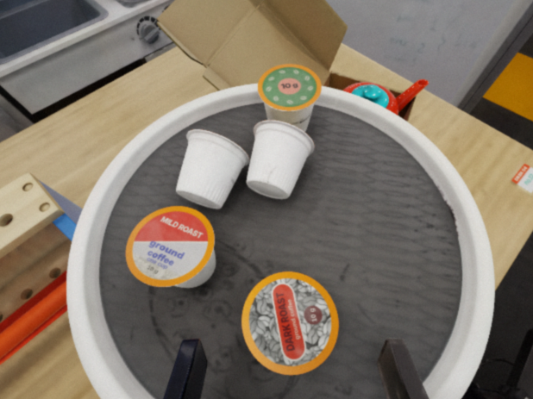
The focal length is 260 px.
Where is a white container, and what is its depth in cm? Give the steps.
Pixel: (300, 342)
Endpoints: (254, 287), (325, 359)
Apparent size = sqrt((325 - 254)^2 + (359 - 287)^2) = 101 px
True size ≈ 5.0 cm
Distance from the camera = focal length * true size / apparent size = 260 * 5.0 / 101 = 12.9 cm
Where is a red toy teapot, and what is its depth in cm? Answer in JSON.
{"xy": [396, 108], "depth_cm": 38.6}
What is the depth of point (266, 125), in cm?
18.9
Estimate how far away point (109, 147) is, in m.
0.457
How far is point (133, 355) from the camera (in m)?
0.165
